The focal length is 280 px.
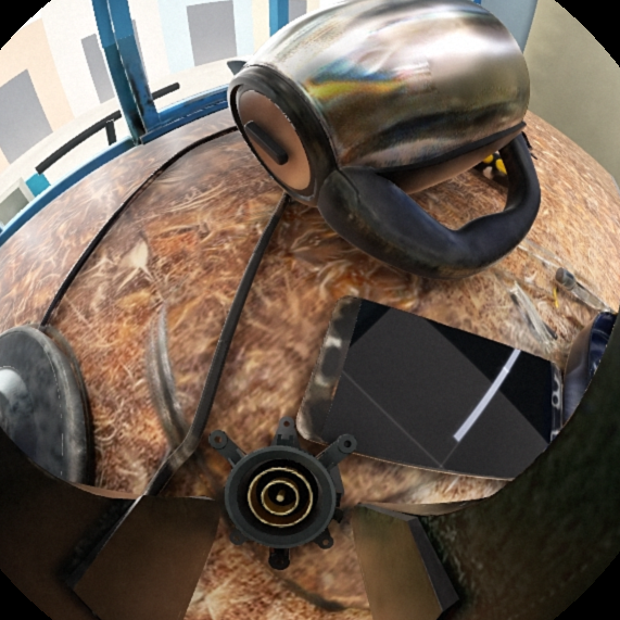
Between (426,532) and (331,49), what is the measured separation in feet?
0.501

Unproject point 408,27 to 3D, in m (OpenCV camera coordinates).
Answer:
(0.047, -0.129, 0.072)

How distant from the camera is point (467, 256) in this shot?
127mm

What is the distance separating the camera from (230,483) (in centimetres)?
7.5

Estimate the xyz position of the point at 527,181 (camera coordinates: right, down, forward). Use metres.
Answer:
(0.153, -0.089, 0.135)

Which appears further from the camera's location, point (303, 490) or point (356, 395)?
point (356, 395)

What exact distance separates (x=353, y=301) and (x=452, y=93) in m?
0.117

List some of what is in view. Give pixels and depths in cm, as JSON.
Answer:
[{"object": "black bar", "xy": [58, 153], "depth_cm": 39.1}, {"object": "silver electric kettle", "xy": [447, 68], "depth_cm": 8.2}, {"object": "smartphone", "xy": [433, 425], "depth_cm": 10.3}, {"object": "clear handled screwdriver", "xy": [586, 296], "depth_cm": 14.2}, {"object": "black kettle base connector", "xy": [258, 501], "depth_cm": 8.4}, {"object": "black cord", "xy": [225, 349], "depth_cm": 12.0}]

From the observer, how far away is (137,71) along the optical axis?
165 mm

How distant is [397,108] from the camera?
0.298ft

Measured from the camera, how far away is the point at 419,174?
4.81 inches

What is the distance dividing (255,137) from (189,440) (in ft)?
0.501

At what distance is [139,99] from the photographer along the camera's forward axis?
0.630 feet

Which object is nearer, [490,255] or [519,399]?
[519,399]

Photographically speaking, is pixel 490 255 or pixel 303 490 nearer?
pixel 303 490

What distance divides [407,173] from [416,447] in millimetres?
126

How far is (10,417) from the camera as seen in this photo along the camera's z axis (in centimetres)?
7.4

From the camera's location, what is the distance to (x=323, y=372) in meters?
0.115
